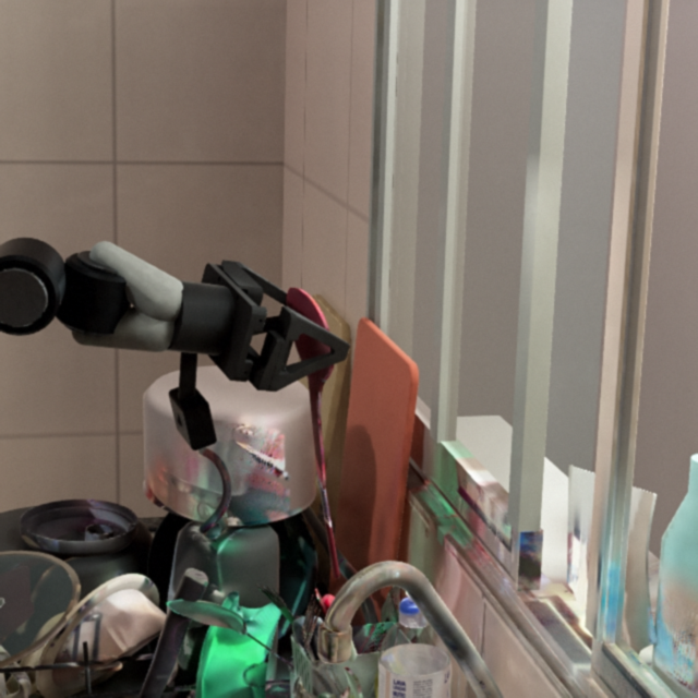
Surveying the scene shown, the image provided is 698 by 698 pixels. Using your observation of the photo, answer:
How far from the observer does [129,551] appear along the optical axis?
60.91 inches

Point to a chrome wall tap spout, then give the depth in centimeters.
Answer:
(350,599), 93.4 centimeters

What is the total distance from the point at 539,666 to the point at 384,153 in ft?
2.210

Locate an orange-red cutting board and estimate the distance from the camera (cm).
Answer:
(366,481), 157.7 cm

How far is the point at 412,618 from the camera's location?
1.194 meters

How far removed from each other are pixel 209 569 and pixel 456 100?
20.12 inches

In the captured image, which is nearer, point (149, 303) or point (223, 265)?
point (149, 303)

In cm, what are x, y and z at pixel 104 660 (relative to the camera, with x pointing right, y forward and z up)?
(-23.5, 138.5, -29.9)

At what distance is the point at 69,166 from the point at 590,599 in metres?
1.352

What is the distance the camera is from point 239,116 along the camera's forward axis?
2.180 m

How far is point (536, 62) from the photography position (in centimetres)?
108.7

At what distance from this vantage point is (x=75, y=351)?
2211 mm

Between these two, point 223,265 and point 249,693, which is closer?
point 223,265

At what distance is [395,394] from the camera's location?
1.482 meters

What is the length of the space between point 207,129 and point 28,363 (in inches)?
17.67

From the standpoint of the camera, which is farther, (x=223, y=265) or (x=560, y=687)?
(x=223, y=265)

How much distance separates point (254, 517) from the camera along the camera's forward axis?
1.463 m

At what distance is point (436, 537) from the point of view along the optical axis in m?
1.365

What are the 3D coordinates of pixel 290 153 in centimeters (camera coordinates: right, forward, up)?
(-8.7, 214.9, 29.1)

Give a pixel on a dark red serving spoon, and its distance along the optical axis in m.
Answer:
(322, 376), 1.223 m

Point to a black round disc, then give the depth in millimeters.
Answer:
[51,522], 1606 millimeters
